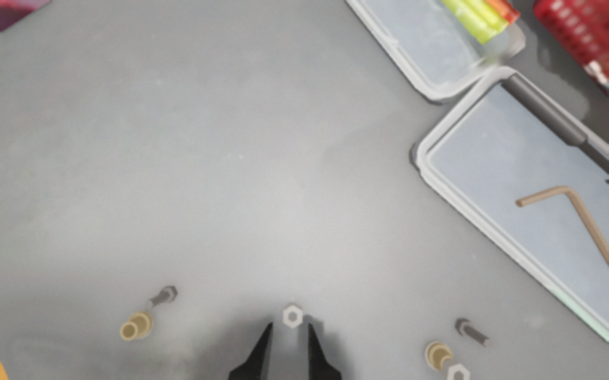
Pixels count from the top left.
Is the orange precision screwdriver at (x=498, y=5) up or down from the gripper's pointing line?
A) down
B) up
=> B) up
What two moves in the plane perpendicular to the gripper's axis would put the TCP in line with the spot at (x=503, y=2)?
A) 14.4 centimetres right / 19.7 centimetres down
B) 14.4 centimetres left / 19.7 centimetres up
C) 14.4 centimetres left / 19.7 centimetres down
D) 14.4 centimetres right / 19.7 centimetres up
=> D) 14.4 centimetres right / 19.7 centimetres up
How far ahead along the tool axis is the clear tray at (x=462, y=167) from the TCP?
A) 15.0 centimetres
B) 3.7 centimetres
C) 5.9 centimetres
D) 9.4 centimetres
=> B) 3.7 centimetres
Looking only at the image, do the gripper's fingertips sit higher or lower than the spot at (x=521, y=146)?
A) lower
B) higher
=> A) lower
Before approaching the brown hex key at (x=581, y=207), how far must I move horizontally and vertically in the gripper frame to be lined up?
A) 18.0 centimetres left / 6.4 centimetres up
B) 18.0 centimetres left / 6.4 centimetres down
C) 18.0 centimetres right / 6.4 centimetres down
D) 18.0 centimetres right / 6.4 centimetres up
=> D) 18.0 centimetres right / 6.4 centimetres up
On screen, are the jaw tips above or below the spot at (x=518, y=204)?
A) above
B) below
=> B) below
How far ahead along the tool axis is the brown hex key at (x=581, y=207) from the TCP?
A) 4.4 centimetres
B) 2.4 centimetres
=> B) 2.4 centimetres
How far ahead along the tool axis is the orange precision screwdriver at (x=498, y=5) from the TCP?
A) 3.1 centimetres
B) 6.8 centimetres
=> B) 6.8 centimetres
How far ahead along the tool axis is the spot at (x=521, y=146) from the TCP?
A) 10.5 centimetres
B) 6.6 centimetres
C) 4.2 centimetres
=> C) 4.2 centimetres
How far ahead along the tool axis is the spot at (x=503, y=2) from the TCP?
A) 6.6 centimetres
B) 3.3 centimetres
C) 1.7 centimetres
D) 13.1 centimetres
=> A) 6.6 centimetres
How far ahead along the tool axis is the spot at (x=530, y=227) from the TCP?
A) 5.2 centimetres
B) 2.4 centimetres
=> B) 2.4 centimetres
